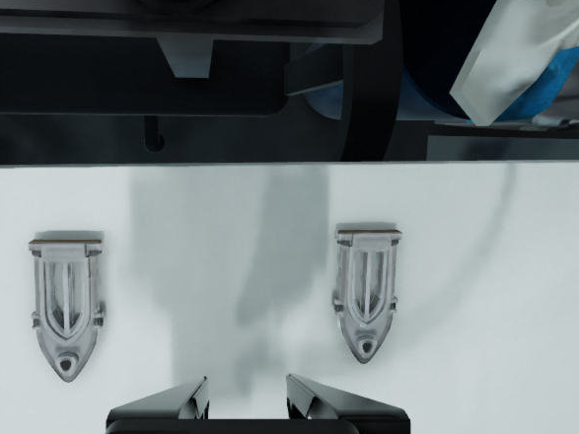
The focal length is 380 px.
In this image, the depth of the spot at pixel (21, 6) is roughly 14cm.
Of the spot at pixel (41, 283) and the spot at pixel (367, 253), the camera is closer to the spot at pixel (41, 283).
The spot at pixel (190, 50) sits 29cm from the camera.
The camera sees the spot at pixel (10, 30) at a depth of 16cm.
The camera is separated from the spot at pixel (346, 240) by 21cm.
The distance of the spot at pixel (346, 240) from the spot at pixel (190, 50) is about 21cm.
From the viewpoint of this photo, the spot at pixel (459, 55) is 71cm away.
